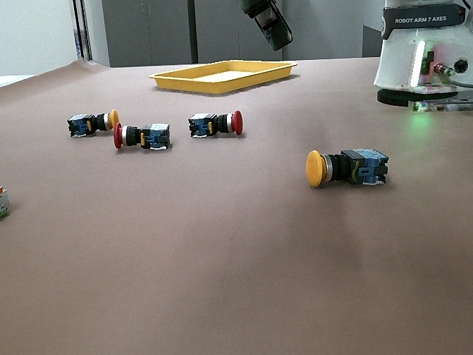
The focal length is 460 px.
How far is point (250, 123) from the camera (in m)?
0.782
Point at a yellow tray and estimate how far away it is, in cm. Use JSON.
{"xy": [216, 72], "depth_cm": 135.5}
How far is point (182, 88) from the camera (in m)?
1.131
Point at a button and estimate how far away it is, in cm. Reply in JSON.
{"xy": [368, 161], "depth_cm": 48.3}
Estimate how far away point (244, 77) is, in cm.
107.5
